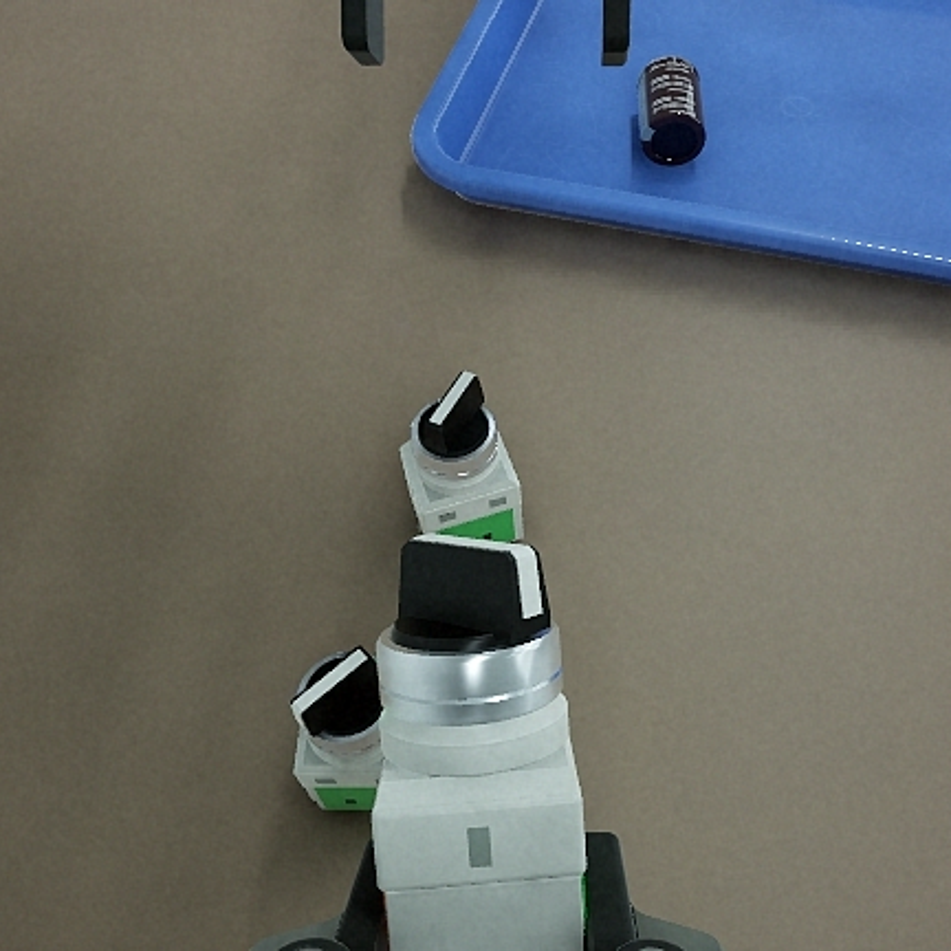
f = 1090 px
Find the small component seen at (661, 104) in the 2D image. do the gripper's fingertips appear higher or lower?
lower

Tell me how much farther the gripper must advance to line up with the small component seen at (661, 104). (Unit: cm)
33.2 centimetres

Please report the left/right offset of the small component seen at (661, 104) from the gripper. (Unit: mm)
65 millimetres to the right

